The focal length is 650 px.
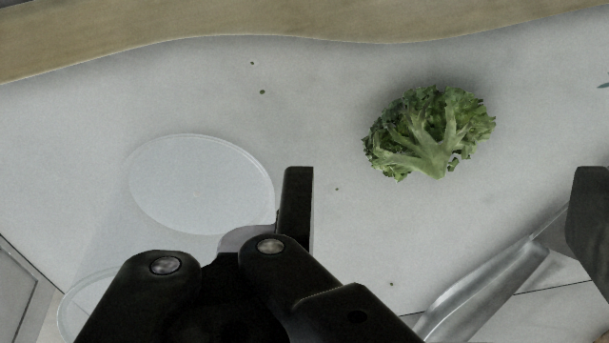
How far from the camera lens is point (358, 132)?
9.06 inches

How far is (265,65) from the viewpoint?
0.211 meters

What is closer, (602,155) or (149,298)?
(149,298)

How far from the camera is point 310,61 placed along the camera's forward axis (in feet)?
0.689

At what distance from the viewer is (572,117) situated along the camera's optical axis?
0.223 meters

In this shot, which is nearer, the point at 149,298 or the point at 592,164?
the point at 149,298

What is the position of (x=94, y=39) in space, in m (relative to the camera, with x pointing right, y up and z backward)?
(-0.064, 0.040, -0.198)

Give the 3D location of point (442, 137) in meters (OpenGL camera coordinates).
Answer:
(0.045, 0.011, -0.215)

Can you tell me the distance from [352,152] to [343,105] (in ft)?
0.072

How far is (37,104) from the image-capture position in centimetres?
22.4

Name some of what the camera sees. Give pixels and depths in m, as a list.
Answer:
- small broccoli floret (441, 119): 0.205 m

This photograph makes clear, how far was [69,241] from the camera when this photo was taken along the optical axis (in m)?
0.275

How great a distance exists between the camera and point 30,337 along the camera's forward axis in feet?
4.867

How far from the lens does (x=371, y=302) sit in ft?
0.323

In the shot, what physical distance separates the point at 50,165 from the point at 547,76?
0.180 meters

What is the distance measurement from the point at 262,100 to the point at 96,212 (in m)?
0.090

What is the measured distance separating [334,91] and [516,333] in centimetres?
18.5

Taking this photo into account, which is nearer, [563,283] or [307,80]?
[307,80]
